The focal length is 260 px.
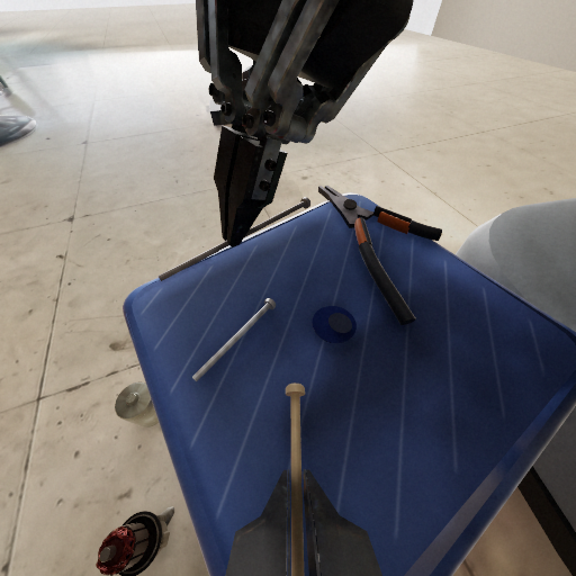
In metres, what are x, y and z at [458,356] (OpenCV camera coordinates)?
(0.098, 0.039, 0.147)

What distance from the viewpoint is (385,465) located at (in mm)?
118

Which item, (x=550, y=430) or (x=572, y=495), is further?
(x=572, y=495)

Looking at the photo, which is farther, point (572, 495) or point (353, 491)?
point (572, 495)

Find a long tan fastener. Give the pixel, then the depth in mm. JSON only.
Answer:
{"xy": [296, 473], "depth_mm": 86}

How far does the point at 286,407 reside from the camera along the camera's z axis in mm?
134

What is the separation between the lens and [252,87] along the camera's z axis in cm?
9.5

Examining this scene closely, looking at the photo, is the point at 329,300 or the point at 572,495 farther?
the point at 572,495

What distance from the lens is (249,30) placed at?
3.89 inches

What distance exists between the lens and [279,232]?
21.7 cm

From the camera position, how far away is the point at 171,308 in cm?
17.3

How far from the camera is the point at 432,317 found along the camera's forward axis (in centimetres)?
16.3

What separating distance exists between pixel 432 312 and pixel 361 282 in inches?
1.90

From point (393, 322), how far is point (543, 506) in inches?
15.59

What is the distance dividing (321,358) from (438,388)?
2.51 inches

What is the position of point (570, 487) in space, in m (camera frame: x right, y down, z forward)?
(0.324, 0.228, 0.292)

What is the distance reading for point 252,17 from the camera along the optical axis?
3.80 inches

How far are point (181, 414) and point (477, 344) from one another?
172mm

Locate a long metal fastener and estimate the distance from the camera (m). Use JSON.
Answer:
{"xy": [225, 243], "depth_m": 0.155}
